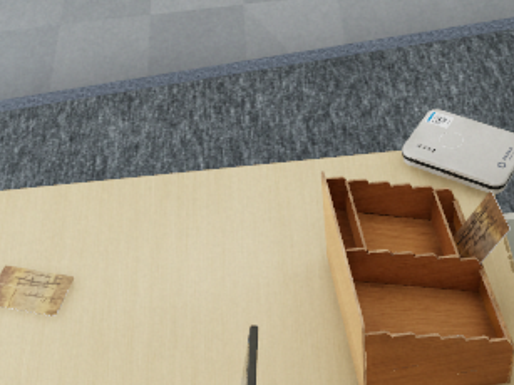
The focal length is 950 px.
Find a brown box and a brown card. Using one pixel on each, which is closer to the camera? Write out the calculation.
Brown box: pixel (416, 283), depth ≈ 92.7 cm
Brown card: pixel (19, 290), depth ≈ 104.1 cm
Comparison: 92.7 < 104.1
Answer: brown box
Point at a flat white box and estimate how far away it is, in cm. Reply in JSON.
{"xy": [434, 138], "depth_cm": 110.1}
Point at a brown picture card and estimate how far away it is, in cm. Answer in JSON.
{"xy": [471, 241], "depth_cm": 94.3}
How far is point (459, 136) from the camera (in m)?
1.10
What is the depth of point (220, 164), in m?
2.15
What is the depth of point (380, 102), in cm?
222.3
